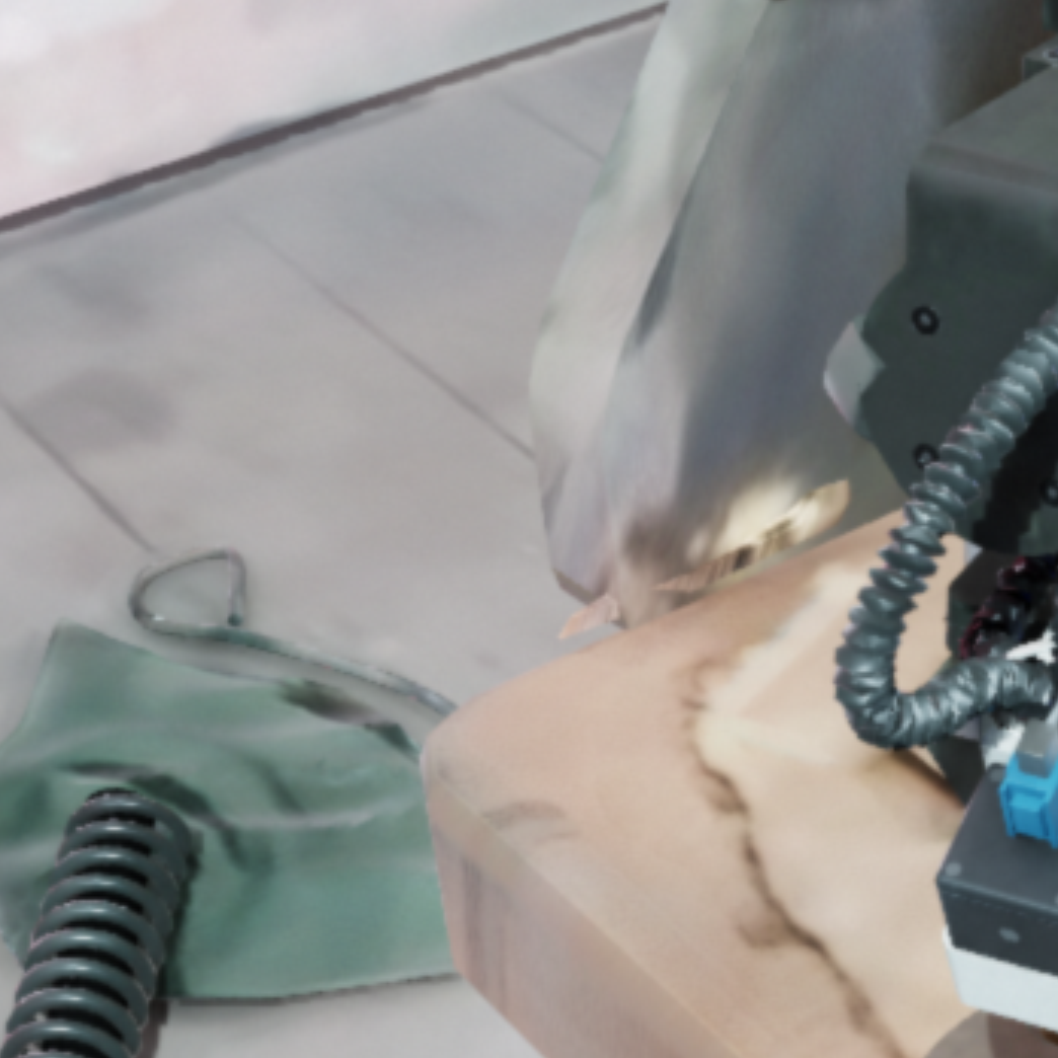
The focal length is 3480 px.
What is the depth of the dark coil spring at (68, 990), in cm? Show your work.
Physical size ≈ 5.7 cm
Edge pixels: (21, 978), (148, 1011)
Size in the image = √((148 - 21)² + (1011 - 978)²) = 131 px
Depth = focal length · physical size / size in the image = 3480 · 5.7 / 131 = 151.4 cm
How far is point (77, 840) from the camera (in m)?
1.569
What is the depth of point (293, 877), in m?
1.615
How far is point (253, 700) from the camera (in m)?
1.742
